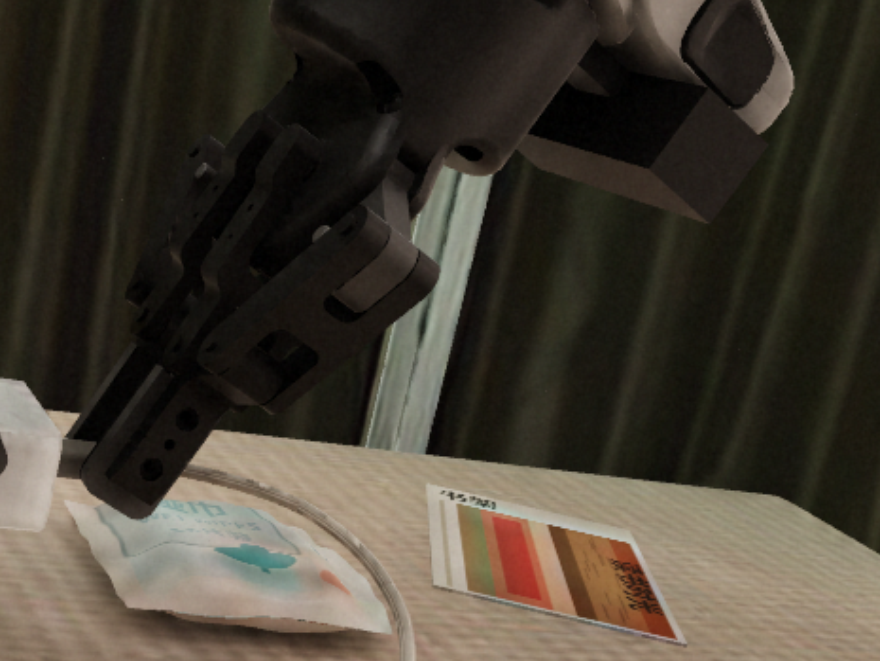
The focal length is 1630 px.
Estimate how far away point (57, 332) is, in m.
0.830
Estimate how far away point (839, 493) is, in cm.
88.8
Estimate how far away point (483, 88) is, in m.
0.398
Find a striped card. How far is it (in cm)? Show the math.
Pixel: (595, 565)
Opposite edges: (429, 535), (660, 589)
Size in pixels = √((660 − 429)² + (589 − 535)²) = 237 px
True size ≈ 9.3 cm
Depth = focal length × true size / size in pixels = 1630 × 9.3 / 237 = 64.0 cm
